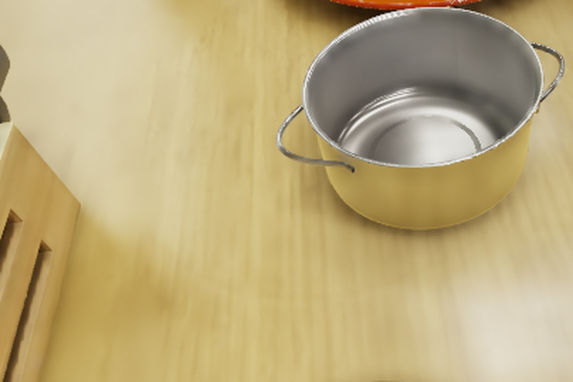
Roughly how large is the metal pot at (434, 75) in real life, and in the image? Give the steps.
Physical size ≈ 12.3 cm
Opposite edges: (313, 60), (524, 163)
Apparent size = √((524 - 313)² + (163 - 60)²) = 235 px
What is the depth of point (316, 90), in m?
0.310
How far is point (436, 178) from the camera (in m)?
0.266
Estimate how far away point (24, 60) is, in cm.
43.9
